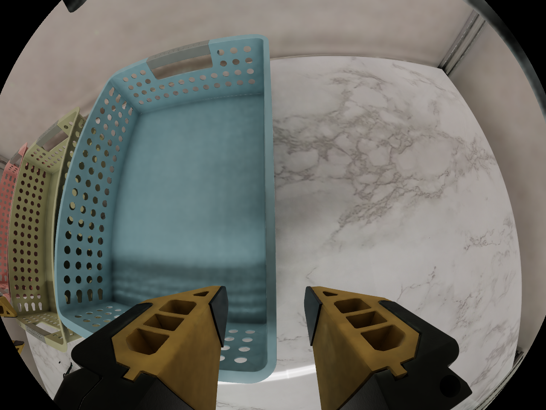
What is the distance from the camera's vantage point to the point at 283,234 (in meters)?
0.195

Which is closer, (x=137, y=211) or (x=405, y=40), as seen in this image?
(x=137, y=211)

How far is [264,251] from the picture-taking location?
0.616 ft

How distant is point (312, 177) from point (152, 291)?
212 millimetres

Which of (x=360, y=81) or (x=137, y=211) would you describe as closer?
(x=137, y=211)

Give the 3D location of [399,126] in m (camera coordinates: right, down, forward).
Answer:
(0.172, -0.107, 0.225)

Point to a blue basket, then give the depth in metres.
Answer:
(198, 190), 0.206 metres

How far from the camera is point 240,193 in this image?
0.203 metres

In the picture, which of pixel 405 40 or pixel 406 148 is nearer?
pixel 406 148

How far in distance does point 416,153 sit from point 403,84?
0.141 metres

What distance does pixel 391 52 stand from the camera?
0.287 metres

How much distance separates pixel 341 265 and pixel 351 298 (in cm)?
12.4

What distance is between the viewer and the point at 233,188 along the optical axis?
0.205m

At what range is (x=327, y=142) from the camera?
0.219 meters

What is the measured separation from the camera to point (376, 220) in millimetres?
195

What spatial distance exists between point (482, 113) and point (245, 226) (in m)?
0.560

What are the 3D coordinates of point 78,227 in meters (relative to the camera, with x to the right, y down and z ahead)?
(-0.203, 0.023, 0.142)

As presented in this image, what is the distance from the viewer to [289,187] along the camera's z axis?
0.207 metres

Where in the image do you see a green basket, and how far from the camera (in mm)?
[49,192], 220 mm
